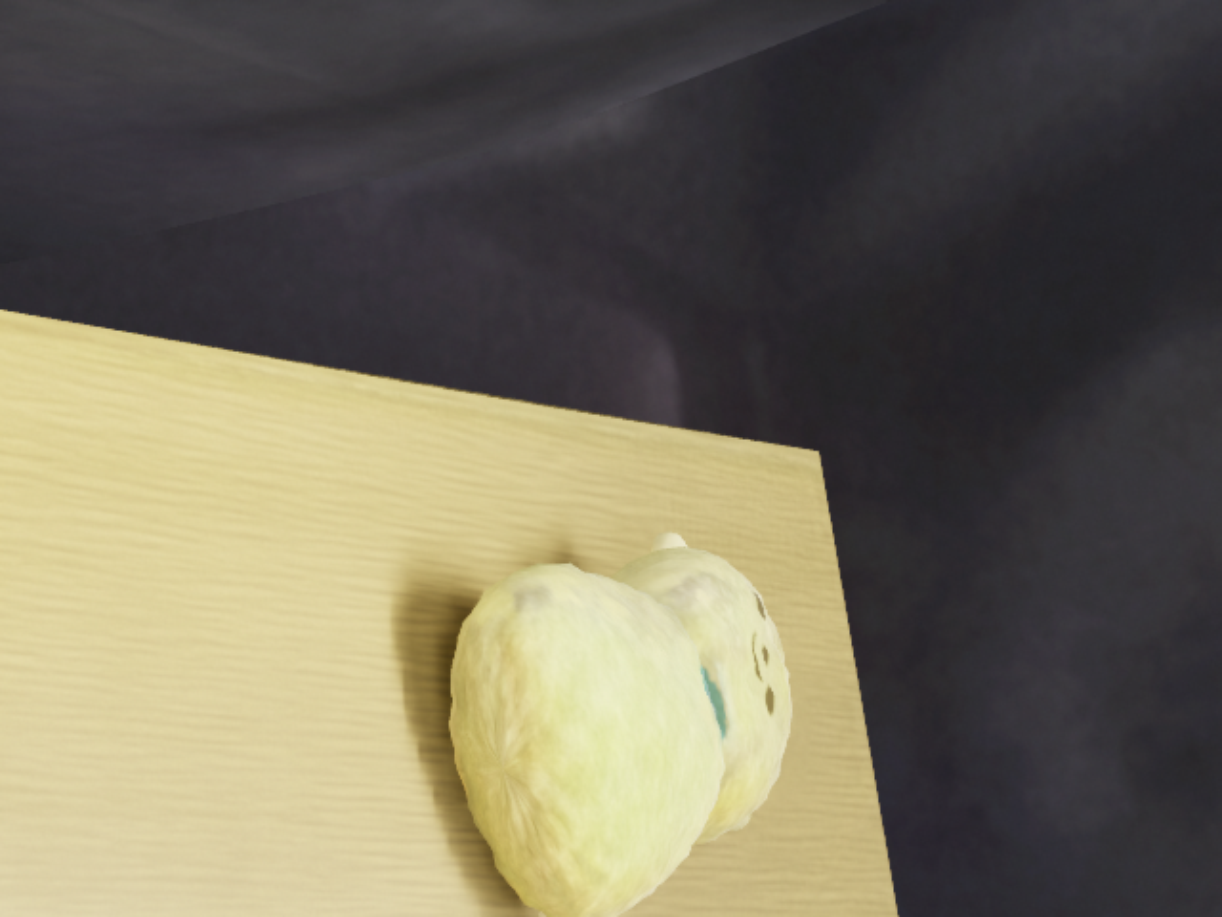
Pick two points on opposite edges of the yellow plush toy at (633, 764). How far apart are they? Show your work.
True size ≈ 13.0 cm
Opposite edges: (586, 573), (662, 882)
Apparent size = √((662 − 586)² + (882 − 573)²) = 318 px
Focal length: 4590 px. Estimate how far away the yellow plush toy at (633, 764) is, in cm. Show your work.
Depth = focal length × true size ÷ apparent size = 4590 × 13.0 ÷ 318 = 187.6 cm
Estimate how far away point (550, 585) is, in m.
1.846
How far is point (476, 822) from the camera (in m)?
1.874
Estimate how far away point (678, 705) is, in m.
1.860
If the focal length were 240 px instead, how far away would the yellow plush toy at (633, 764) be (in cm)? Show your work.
Depth = focal length × true size ÷ apparent size = 240 × 13.0 ÷ 318 = 9.8 cm
